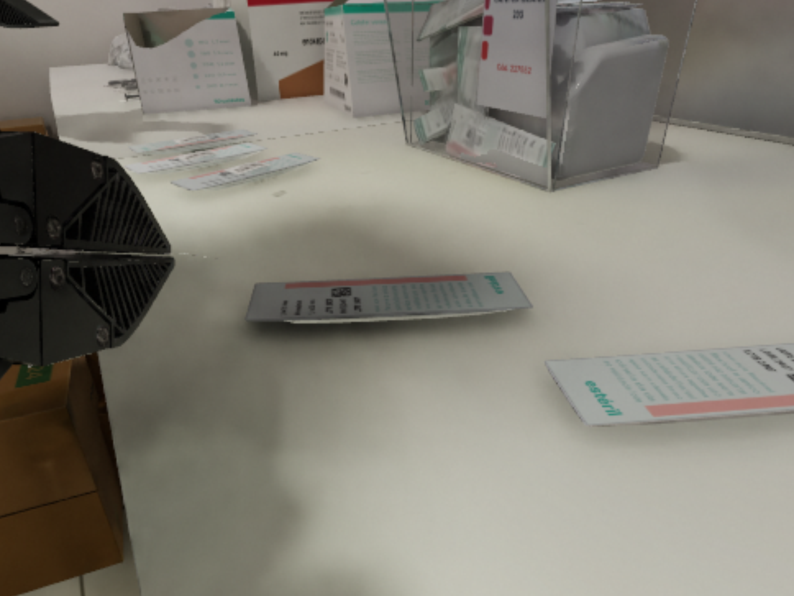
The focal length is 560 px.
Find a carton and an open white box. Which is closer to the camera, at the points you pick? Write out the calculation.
Carton: at (43, 555), depth ≈ 132.9 cm
Open white box: at (187, 51), depth ≈ 73.8 cm
Comparison: 73.8 < 132.9
Closer to the camera: open white box
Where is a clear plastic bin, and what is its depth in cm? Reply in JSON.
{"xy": [576, 35], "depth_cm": 35.4}
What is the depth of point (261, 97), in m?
0.836
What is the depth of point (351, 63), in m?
0.657
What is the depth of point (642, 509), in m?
0.154
